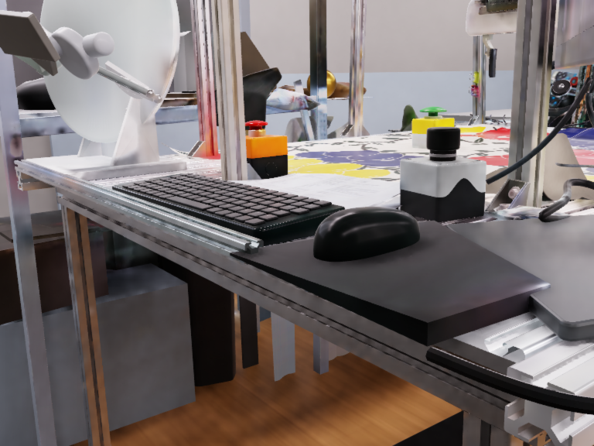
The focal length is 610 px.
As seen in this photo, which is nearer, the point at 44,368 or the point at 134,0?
the point at 134,0

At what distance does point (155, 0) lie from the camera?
105.9 cm

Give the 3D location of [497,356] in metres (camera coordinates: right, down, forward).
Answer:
(0.121, 0.081, 0.367)

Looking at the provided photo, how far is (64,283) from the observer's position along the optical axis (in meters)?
1.724

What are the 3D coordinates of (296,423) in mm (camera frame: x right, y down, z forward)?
(-1, 613, 1857)

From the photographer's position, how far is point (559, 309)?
0.374 metres

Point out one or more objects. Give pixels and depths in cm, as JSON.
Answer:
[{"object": "mouse", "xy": [358, 241], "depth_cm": 49.3}, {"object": "push-button control box", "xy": [426, 194], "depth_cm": 67.2}]

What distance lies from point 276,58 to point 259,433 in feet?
6.076

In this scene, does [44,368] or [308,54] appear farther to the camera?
[308,54]

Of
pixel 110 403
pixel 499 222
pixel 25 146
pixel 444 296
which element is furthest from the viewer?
pixel 25 146

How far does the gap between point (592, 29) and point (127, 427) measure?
176.6cm

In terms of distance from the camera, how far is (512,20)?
1215 millimetres

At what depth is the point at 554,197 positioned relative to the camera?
743 millimetres

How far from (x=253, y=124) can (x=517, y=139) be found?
44.1 centimetres

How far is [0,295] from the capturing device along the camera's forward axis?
1.602m

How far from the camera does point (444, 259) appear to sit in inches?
18.80

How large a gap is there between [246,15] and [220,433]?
147.9cm

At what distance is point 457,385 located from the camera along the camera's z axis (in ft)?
1.484
